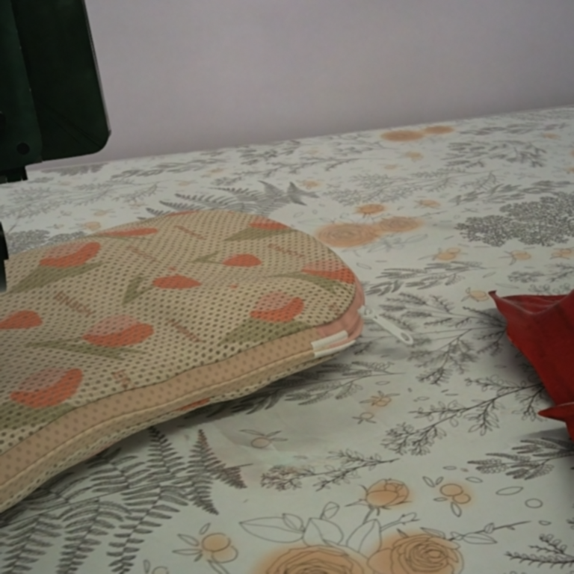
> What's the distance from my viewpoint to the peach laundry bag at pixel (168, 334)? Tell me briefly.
0.399 meters from the camera.
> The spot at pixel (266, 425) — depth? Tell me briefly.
I'd say 0.410 meters.
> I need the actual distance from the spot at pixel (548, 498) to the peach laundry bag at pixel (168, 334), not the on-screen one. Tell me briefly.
Best guess: 0.174 meters.
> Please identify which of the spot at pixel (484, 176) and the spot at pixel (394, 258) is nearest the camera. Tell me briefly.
The spot at pixel (394, 258), it seems.
